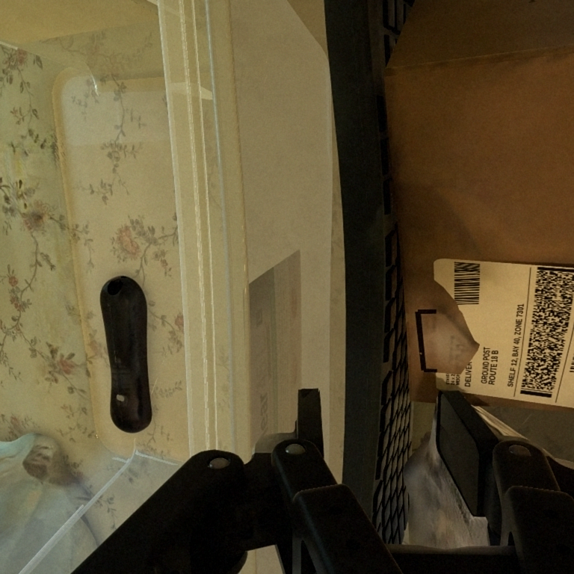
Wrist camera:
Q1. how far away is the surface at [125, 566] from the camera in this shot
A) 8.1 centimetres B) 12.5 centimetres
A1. A

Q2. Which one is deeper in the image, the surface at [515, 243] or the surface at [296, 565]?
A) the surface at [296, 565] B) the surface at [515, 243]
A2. B

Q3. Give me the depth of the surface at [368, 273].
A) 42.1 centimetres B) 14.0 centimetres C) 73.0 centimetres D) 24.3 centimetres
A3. D

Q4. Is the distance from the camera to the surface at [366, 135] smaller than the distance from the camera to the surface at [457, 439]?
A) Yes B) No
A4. B

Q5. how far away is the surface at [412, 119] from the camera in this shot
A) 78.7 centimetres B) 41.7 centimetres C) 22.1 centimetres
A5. C

